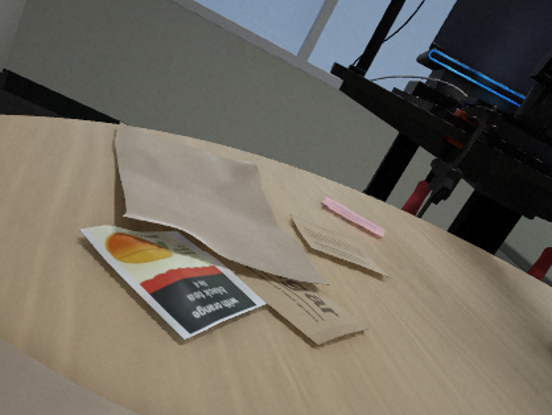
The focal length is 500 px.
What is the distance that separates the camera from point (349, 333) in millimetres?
233

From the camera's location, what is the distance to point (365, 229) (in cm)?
42.9

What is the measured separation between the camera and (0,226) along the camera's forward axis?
181mm

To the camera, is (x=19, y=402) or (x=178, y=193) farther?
(x=178, y=193)

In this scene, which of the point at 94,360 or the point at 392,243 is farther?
the point at 392,243

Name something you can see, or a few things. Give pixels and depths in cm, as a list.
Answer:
- brown napkin [152, 185]: 27.5 cm
- tea bag packet [197, 280]: 20.0 cm
- pink sweetener packet [353, 218]: 42.6 cm
- brown sugar packet [355, 251]: 34.9 cm

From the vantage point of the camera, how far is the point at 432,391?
22.9cm

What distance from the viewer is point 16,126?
266 millimetres

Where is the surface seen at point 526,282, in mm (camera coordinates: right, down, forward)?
(280, 83, 566)

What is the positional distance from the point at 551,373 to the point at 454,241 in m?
0.257

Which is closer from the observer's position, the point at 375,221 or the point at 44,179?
the point at 44,179

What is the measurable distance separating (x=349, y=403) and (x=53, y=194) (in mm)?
151

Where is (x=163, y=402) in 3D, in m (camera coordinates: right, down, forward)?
(-0.032, 0.056, 0.144)

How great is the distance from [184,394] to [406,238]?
0.354 meters

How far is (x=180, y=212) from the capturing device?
254 mm

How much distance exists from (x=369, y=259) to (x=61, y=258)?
8.70 inches

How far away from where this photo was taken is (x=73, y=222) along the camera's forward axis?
20.7 centimetres

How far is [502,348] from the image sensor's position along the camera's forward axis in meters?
0.328
